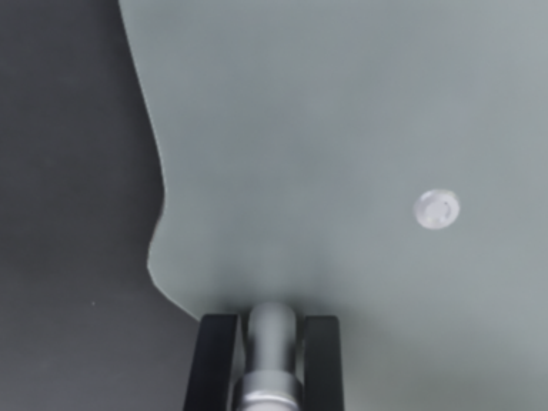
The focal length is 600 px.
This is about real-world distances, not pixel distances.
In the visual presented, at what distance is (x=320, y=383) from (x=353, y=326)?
27 mm

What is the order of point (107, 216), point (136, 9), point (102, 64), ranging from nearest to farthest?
point (136, 9)
point (102, 64)
point (107, 216)

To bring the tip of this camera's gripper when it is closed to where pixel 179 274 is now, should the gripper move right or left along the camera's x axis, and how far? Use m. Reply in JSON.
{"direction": "left", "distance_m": 0.018}

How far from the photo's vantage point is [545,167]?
10.3 cm

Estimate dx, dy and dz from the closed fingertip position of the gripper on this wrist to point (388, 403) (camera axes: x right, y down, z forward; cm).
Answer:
(2.7, 1.8, 1.8)

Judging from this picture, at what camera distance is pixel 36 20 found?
11.6 centimetres

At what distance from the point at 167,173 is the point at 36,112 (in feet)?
0.13

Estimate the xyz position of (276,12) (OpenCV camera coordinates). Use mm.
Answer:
(0, -29, 89)

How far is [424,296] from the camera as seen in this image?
0.12 meters

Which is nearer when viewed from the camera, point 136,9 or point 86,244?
point 136,9

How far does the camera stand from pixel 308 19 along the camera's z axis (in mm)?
90

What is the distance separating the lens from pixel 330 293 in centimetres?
12.1

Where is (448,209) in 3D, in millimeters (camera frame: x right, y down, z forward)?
(32, 1, 108)

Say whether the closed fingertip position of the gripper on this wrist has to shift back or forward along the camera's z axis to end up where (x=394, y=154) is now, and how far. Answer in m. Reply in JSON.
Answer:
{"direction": "back", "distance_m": 0.019}

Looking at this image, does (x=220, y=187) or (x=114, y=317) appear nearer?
(x=220, y=187)

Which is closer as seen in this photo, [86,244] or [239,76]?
[239,76]

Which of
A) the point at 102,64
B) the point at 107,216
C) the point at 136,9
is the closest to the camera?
the point at 136,9

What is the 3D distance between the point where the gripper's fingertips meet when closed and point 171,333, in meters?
0.05

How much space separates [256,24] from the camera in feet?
0.30

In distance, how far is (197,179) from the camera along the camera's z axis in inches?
4.17

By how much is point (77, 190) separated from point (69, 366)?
6.1 centimetres

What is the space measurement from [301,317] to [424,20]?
0.06 meters

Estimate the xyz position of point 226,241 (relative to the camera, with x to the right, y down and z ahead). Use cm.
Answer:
(-0.9, 0.7, 11.4)

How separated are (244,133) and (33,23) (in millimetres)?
49

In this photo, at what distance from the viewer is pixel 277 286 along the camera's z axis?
120 millimetres

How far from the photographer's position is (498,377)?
5.30 inches
